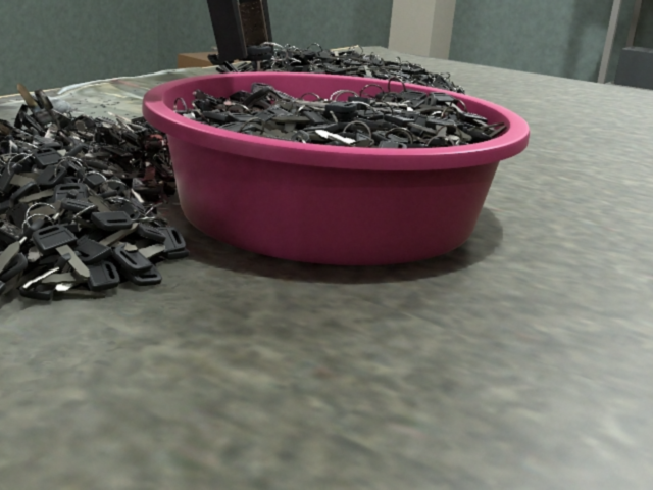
which is nearer, the point at x=482, y=182 or the point at x=40, y=264
Use a full sentence.
From the camera's viewpoint, the closer of the point at x=482, y=182 and the point at x=40, y=264 is the point at x=40, y=264.
How far into the scene is the point at x=432, y=181, counting from the camera, in centimeters? Use a full sentence.
From where the picture was taken, the point at x=432, y=181 is about 57.6 cm away.
In this image, which is closer: the point at x=305, y=249 or the point at x=142, y=140? Use a full sentence.
For the point at x=305, y=249 versus the point at x=142, y=140, closer to the camera is the point at x=305, y=249.
How far from the point at x=142, y=140 is the point at x=305, y=249, in centimeters? Use a full sentence.
The real-world distance between the point at x=305, y=249 and the point at x=142, y=140 is approximately 23.6 cm.
So how far is the point at x=40, y=264 from the point at x=482, y=182, in centimeters? Use a full sentence.
The point at x=40, y=264 and the point at x=482, y=182 are 33.8 cm apart.
Tell me how far into the scene the point at x=209, y=196 sits, measured from the camera. Use centimeters. Use a full sentence.
In camera coordinates, the point at x=209, y=196 has a depth of 60.6 cm.
